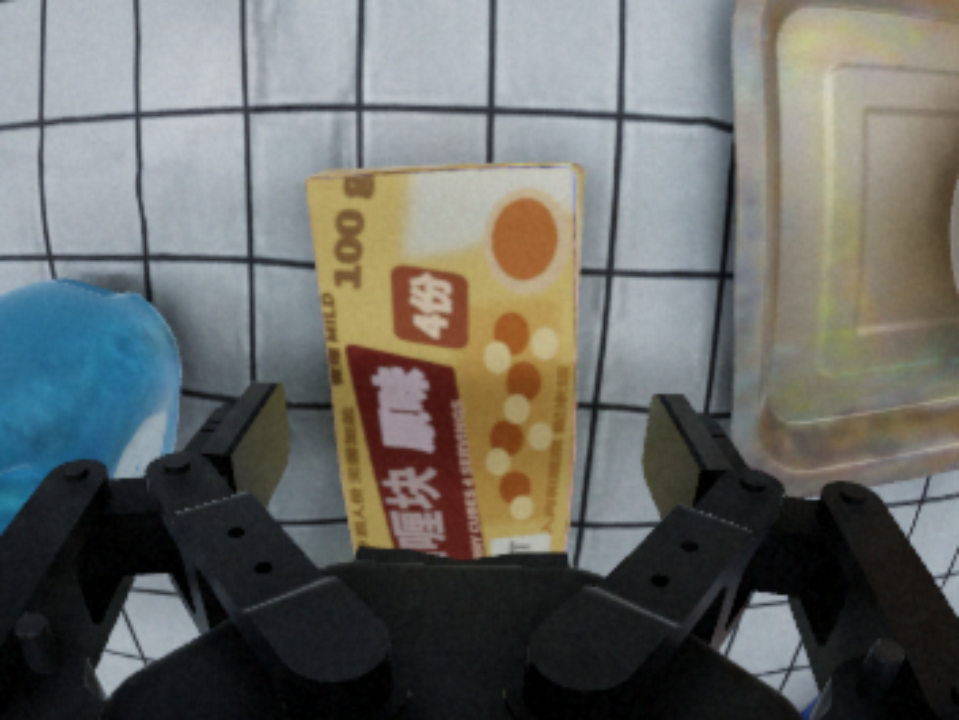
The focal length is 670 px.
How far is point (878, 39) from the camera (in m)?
0.171
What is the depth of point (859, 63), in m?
0.174
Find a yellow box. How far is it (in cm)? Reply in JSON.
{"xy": [419, 264], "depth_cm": 17.8}
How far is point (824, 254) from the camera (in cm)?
19.3
